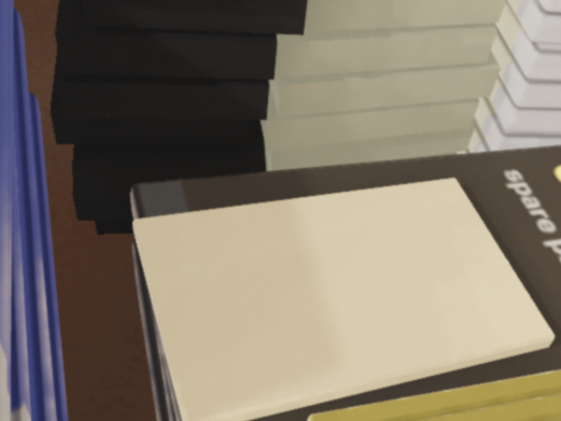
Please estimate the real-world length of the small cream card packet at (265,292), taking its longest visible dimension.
8.8 centimeters
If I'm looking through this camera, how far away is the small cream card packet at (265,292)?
16.1 centimeters
